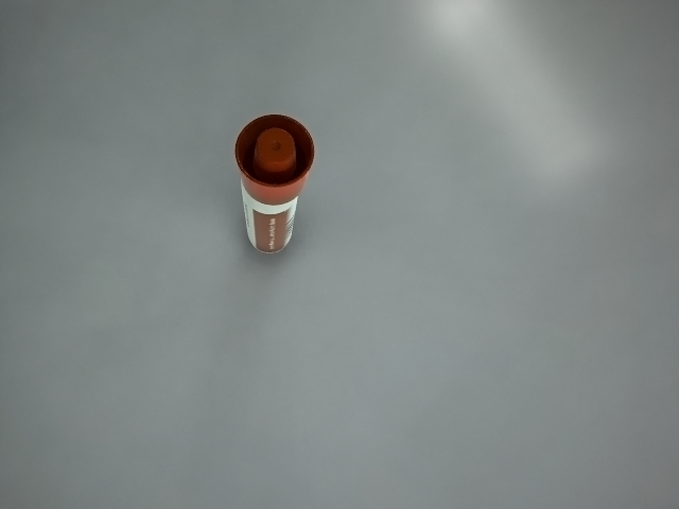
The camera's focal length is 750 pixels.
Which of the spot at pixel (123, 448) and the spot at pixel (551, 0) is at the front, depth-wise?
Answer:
spot at pixel (123, 448)
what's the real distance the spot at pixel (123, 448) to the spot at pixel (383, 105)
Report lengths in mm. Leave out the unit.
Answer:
169
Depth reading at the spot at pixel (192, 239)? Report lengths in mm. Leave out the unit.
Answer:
293
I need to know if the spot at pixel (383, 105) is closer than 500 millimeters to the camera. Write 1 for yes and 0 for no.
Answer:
1
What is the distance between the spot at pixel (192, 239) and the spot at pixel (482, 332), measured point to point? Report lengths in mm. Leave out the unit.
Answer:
121
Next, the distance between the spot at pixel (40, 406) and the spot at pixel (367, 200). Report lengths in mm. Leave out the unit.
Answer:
147
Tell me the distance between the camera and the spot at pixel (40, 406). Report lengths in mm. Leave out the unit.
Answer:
277
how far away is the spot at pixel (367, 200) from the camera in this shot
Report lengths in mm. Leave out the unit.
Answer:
302
